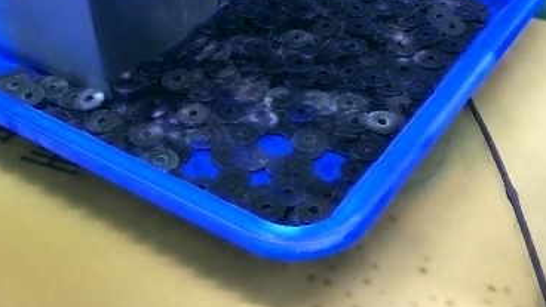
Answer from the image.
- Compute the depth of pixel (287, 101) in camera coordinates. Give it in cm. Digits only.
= 38.2
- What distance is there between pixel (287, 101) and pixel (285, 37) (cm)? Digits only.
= 4.1
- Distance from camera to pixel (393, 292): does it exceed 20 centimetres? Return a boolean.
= true
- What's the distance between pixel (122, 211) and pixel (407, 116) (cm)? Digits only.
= 13.0
